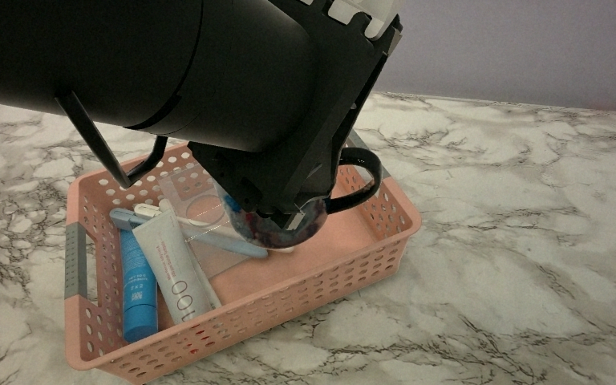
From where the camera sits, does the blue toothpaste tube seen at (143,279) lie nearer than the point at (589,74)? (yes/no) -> Yes.
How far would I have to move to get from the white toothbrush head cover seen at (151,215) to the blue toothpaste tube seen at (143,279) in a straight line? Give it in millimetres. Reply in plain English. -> I'd say 78mm.
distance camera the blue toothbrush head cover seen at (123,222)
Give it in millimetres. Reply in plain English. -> About 417mm.
